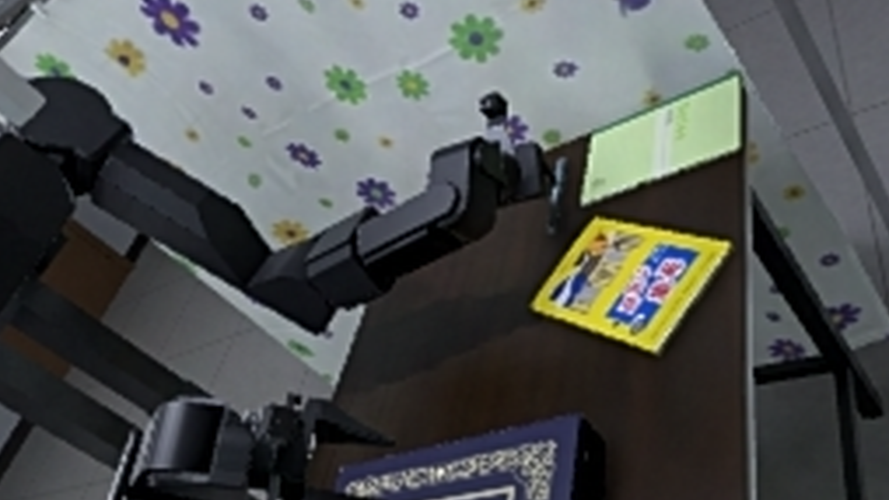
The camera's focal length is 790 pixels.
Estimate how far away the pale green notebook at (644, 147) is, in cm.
101.0
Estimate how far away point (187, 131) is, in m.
1.358
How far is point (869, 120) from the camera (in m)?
1.841
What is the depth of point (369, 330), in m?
1.188
